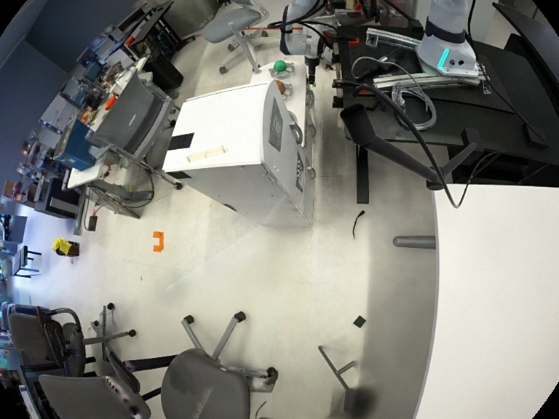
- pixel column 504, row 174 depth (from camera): 0.683 m
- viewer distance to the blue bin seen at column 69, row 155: 0.977 m
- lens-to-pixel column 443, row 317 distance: 0.372 m
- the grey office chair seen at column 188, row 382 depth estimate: 0.700 m
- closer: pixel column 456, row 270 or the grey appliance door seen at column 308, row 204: pixel column 456, row 270
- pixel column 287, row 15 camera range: 0.564 m
